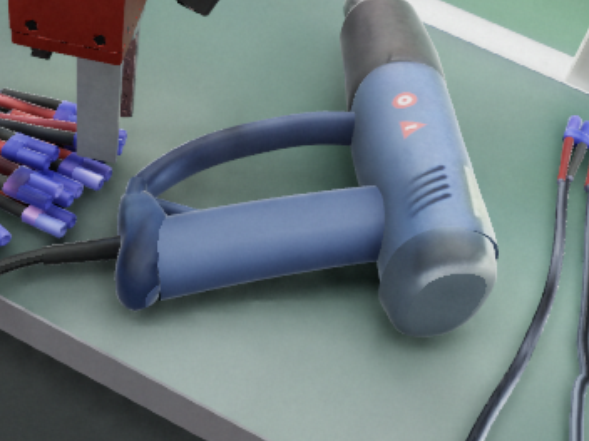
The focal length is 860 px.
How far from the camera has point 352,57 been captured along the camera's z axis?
1.666 ft

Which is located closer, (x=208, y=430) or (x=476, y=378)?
(x=208, y=430)

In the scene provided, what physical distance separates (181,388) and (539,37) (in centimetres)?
44.7

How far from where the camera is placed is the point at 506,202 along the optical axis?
524 mm

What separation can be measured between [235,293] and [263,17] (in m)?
0.255

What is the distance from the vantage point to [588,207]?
0.528m

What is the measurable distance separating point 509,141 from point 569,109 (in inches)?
2.84

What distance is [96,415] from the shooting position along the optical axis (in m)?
1.205

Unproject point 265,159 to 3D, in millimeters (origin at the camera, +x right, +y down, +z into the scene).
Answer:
(-17, -36, 509)

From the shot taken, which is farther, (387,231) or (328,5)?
(328,5)

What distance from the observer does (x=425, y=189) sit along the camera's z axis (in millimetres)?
412

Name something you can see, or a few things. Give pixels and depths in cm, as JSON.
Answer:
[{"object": "blue heat gun", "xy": [397, 174], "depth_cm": 42.8}, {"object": "connector cable", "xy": [69, 129], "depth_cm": 47.1}]

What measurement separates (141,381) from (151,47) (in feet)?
0.827

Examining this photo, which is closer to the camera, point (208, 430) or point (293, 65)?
point (208, 430)

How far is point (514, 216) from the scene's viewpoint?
20.36 inches

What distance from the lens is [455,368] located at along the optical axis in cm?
42.8

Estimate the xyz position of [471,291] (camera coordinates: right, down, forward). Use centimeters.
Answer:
(8.3, 3.3, 40.3)

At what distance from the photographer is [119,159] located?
0.485 metres
